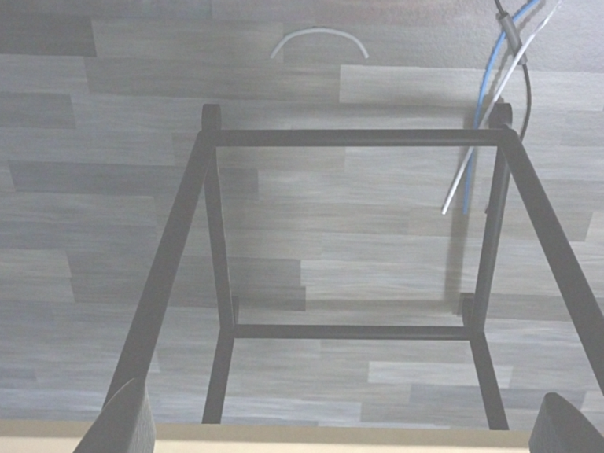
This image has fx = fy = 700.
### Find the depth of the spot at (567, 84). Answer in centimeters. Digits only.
115.3

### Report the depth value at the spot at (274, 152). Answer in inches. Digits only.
49.0

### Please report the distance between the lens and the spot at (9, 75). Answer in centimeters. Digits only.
118.0

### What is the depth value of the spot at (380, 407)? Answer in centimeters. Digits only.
161.0

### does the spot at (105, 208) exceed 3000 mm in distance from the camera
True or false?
False.

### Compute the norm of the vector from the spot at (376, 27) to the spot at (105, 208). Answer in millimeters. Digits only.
601

